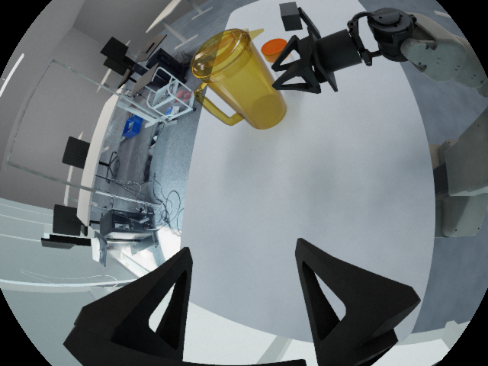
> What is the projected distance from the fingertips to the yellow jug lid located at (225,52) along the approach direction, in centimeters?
26.8 cm.
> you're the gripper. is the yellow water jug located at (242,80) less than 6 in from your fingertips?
No.
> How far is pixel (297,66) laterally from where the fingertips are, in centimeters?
8.0 cm right.
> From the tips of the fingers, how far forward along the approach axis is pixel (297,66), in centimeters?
17.0 cm.
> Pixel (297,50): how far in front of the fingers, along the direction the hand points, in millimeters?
216 mm.
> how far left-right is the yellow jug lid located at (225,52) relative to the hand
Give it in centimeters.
2.6 cm left.
